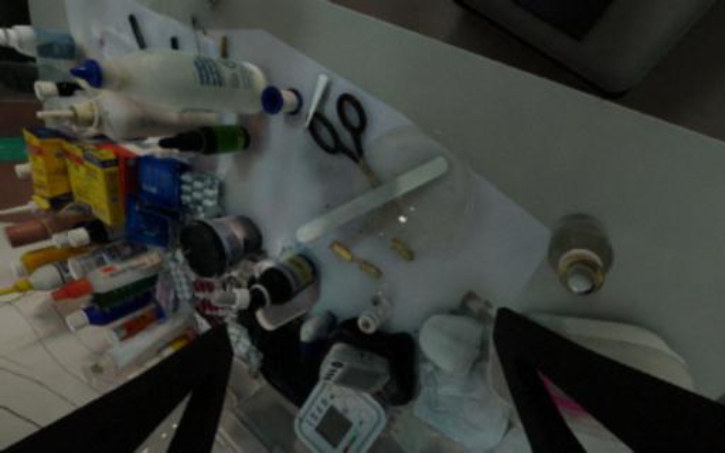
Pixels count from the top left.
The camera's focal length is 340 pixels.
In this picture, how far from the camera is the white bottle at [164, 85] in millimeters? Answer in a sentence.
From the viewpoint of this photo, the white bottle at [164, 85] is 306 millimetres away.
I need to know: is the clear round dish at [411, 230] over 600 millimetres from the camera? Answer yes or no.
No
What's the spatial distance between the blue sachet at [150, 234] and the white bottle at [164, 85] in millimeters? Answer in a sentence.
The white bottle at [164, 85] lies at a distance from the blue sachet at [150, 234] of about 320 millimetres.
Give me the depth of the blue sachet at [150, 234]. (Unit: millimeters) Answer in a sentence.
From the lens, the blue sachet at [150, 234] is about 543 millimetres away.
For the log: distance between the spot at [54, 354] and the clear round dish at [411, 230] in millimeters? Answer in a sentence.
The actual distance between the spot at [54, 354] and the clear round dish at [411, 230] is close to 802 millimetres.
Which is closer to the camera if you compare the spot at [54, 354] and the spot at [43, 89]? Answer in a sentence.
Of the spot at [54, 354] and the spot at [43, 89], the shallower in depth is the spot at [43, 89].
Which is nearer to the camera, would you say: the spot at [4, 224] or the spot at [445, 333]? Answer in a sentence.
Of the spot at [4, 224] and the spot at [445, 333], the lower depth value goes to the spot at [445, 333].
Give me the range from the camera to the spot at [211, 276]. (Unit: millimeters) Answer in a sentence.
The distance from the camera to the spot at [211, 276] comes out to 442 millimetres.
